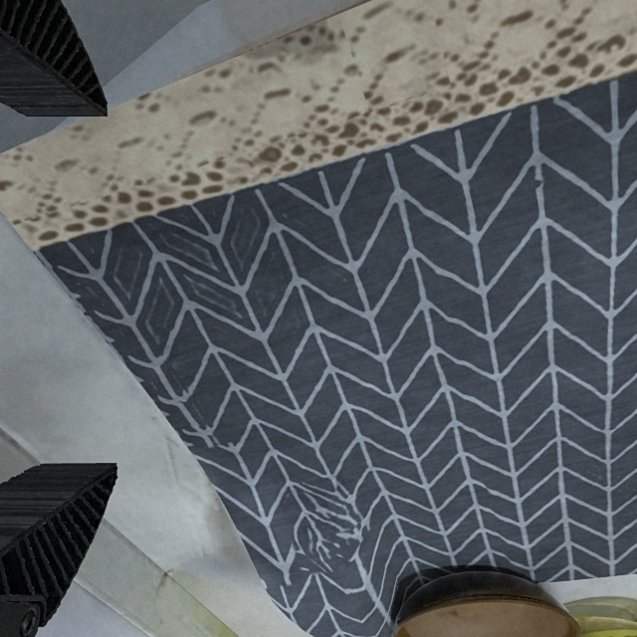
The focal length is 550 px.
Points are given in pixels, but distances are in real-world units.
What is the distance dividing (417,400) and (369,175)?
5.31 inches

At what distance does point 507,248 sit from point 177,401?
0.194 m

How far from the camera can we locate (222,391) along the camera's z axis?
30.4cm

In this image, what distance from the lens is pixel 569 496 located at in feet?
1.151

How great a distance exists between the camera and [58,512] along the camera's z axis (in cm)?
14.0

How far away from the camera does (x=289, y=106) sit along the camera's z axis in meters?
0.204

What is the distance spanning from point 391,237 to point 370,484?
182 millimetres

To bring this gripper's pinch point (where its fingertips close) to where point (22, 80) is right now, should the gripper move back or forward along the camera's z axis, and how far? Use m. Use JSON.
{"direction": "back", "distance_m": 0.052}

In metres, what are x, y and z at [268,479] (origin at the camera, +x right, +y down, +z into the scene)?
(-0.032, 0.102, 0.347)

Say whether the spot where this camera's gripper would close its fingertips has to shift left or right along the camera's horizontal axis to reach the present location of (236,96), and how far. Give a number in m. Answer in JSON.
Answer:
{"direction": "right", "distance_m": 0.043}

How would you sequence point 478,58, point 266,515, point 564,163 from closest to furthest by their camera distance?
point 478,58 < point 564,163 < point 266,515

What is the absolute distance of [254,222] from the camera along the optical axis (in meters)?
0.236

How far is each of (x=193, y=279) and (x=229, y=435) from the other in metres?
0.114

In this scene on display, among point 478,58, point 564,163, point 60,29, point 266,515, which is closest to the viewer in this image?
point 60,29

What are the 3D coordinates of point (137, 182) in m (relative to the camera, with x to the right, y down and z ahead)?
(-0.075, -0.056, 0.227)

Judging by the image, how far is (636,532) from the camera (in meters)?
0.373

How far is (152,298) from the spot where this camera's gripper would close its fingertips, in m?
0.074

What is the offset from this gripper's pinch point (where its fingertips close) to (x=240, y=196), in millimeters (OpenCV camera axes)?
(41, -42, 37)

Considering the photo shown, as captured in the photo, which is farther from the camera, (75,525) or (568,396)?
(568,396)

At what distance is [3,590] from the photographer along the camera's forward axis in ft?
0.384

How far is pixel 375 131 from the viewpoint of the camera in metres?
0.209

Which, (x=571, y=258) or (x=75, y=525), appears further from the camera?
(x=571, y=258)

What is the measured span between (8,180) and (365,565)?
12.36 inches

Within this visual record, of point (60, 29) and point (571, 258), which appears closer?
point (60, 29)

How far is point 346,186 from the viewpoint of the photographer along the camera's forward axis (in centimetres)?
22.3

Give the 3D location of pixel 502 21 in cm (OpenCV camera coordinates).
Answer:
(6.2, -10.0, 18.3)

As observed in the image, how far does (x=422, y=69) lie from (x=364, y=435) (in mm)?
203
